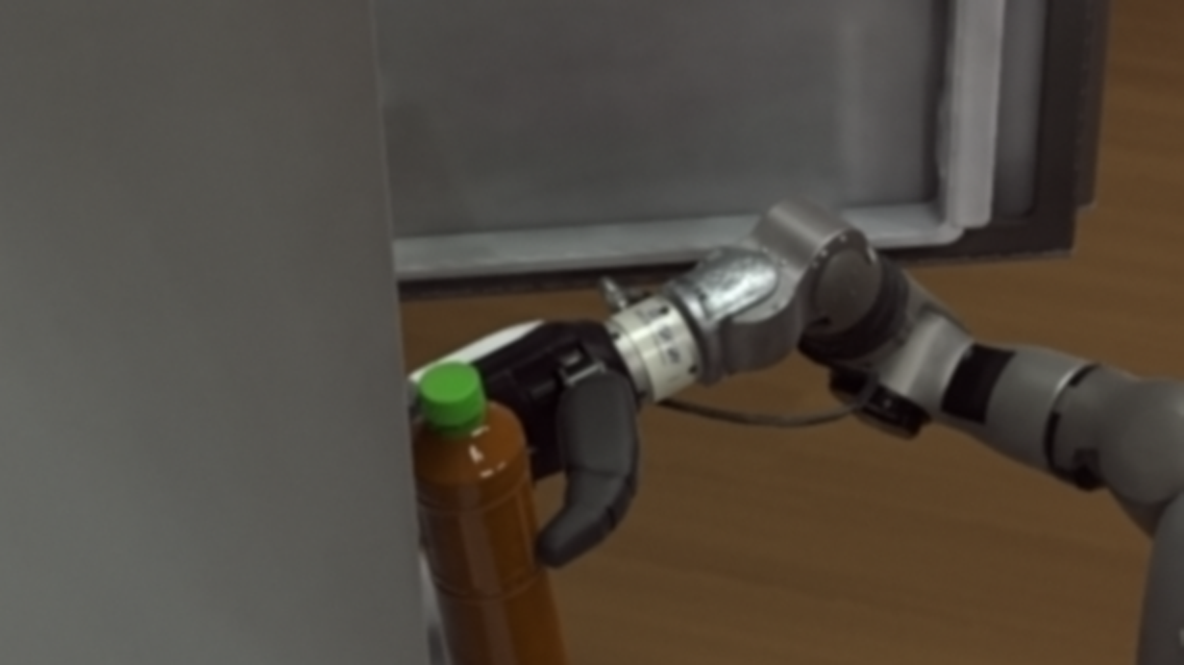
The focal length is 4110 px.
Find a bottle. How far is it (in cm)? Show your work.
Location: (495, 563)
Opposite edges: (427, 571), (533, 550)
Apparent size = sqrt((533 - 427)^2 + (571 - 550)^2) = 108 px
Actual size ≈ 5.5 cm
Depth = focal length * actual size / apparent size = 4110 * 5.5 / 108 = 209.3 cm
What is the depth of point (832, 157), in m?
2.341
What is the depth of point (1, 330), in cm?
171.9
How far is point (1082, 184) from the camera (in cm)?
241.4
